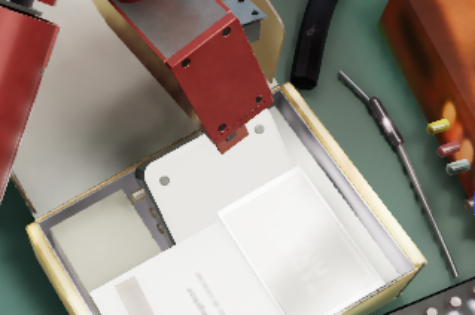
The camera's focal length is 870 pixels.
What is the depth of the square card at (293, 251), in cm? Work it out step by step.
Physical span ≈ 7.1 cm
Opposite edges: (256, 275), (341, 221)
Span in pixels = √((341 − 256)² + (275 − 221)²) = 101 px
Distance = focal length × physical span / span in pixels = 870 × 7.1 / 101 = 61.2 cm
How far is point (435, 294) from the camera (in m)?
0.608
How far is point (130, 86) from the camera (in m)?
0.628
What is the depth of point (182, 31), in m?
0.451
